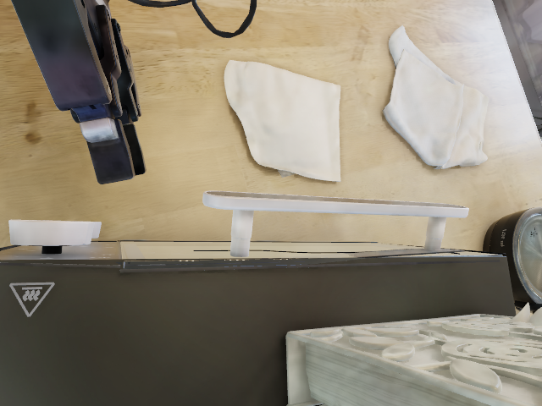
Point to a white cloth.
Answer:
(425, 104)

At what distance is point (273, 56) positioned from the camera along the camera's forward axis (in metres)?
0.483

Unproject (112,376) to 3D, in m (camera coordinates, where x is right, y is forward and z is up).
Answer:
(-0.073, 0.164, -0.080)

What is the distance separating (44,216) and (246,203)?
252mm

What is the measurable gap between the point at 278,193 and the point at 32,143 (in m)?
0.266

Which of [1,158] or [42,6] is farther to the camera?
[1,158]

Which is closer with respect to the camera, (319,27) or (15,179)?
(15,179)

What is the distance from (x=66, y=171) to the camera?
0.359m

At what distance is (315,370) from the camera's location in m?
0.188

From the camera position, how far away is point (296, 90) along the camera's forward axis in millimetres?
473

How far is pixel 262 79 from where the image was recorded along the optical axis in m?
0.455

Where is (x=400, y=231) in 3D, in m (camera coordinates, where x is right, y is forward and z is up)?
(0.185, 0.510, -0.041)

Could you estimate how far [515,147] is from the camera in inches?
25.65

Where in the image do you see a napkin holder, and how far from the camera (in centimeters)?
(517,359), 12.4 centimeters

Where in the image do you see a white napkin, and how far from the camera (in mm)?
(274, 126), 446 mm

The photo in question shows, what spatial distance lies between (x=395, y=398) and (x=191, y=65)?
0.410 meters

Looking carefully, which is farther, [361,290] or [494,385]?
[361,290]

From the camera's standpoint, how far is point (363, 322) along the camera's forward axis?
22.1 centimetres

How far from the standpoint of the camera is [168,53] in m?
0.425

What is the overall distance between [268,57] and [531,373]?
17.76 inches
